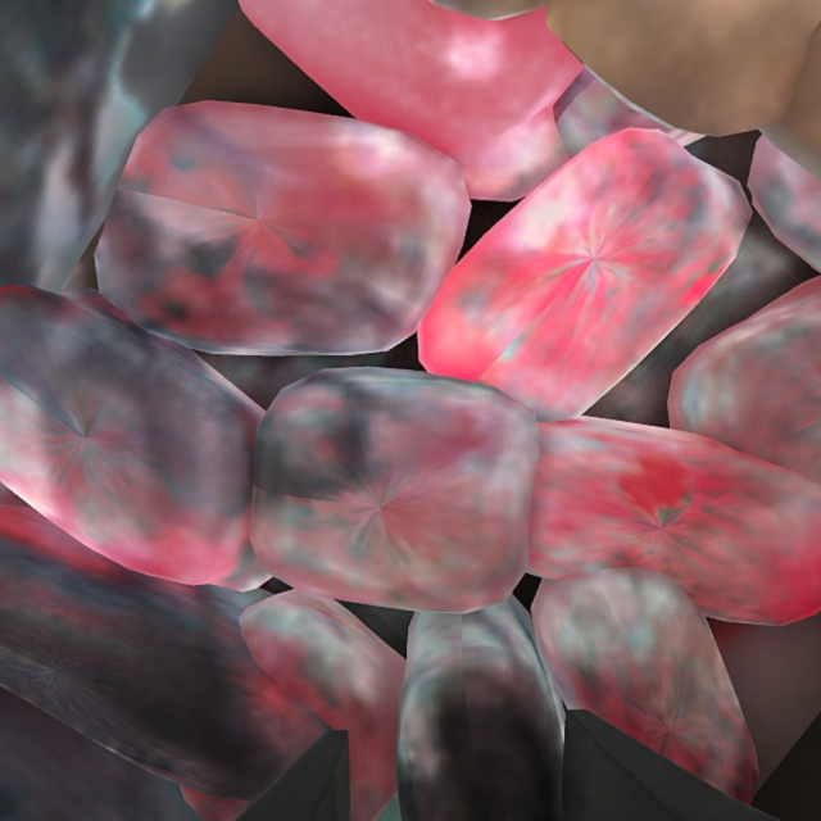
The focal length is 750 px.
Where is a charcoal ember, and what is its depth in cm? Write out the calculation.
Location: (640, 227)
Edges: (477, 383), (700, 160)
Apparent size = √((700 - 477)² + (383 - 160)²) = 315 px
Physical size ≈ 5.1 cm
Distance from the camera = focal length × physical size / apparent size = 750 × 5.1 / 315 = 12.1 cm
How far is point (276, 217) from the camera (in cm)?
12.0
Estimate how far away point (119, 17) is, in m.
0.126
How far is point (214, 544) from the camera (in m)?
0.122
